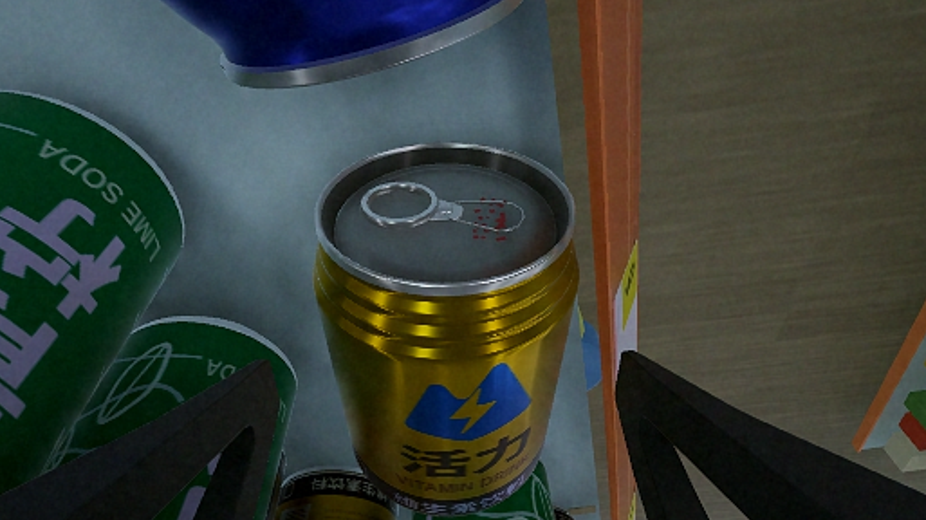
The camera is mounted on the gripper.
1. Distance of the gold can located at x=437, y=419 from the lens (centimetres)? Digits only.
11.1
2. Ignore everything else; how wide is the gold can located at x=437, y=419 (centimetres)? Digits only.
5.4
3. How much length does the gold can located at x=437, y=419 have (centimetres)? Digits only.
10.4
